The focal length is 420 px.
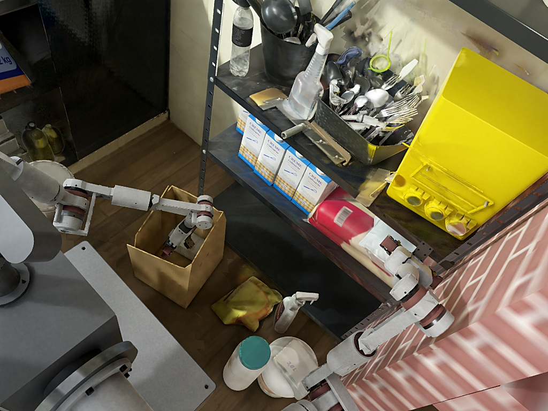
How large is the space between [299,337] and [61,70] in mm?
1250

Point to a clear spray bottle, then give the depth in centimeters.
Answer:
(307, 91), 105.8 centimeters

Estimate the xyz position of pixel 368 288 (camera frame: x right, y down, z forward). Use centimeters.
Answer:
(28.2, 24.5, 125.9)

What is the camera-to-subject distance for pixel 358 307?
164.4 cm

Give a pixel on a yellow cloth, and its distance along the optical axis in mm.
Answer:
(251, 306), 1609 mm

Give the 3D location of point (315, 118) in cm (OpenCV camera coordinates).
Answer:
(10.9, -22.9, 111.2)

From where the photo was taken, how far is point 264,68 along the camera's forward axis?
1201 mm

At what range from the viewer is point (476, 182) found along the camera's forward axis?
0.89 meters

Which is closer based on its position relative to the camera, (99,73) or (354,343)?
(354,343)

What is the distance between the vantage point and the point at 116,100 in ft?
5.50

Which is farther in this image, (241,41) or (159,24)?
(159,24)

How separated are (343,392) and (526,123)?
63.3cm

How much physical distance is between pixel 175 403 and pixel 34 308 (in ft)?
1.97

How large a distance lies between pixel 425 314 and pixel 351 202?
64.8cm

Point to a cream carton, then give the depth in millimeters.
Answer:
(256, 137), 1268 millimeters

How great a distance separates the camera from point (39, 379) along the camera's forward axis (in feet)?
1.78

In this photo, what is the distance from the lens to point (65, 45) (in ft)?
4.34

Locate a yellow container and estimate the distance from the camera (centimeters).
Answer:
[462, 148], 84.9 centimeters

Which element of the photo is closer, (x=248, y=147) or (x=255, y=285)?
(x=248, y=147)

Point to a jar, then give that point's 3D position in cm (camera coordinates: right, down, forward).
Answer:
[243,358], at (-8.6, 43.6, 120.8)

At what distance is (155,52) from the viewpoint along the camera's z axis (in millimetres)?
1669

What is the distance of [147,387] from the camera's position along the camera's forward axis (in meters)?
1.05
